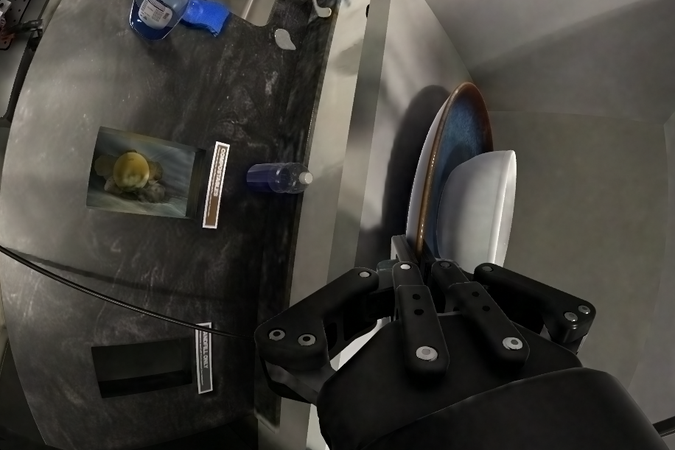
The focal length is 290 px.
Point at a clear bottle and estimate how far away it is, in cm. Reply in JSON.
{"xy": [256, 180], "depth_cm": 58.5}
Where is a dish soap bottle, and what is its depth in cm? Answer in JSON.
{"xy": [149, 15], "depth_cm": 30.8}
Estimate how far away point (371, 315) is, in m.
0.119
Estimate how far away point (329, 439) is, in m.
0.063
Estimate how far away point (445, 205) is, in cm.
19.7
